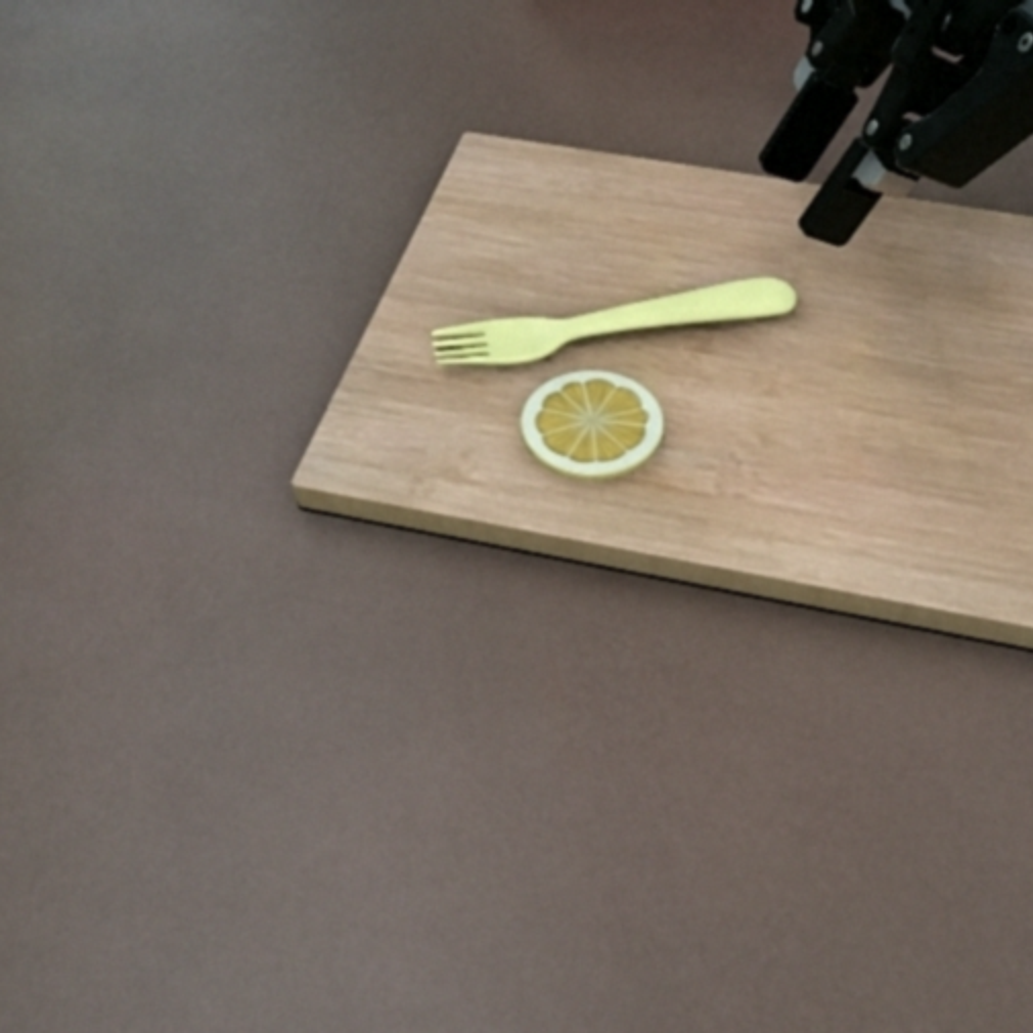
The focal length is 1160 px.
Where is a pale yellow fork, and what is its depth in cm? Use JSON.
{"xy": [702, 305], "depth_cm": 49.8}
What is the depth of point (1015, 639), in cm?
42.7
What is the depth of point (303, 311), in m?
0.530
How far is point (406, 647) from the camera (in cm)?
43.1
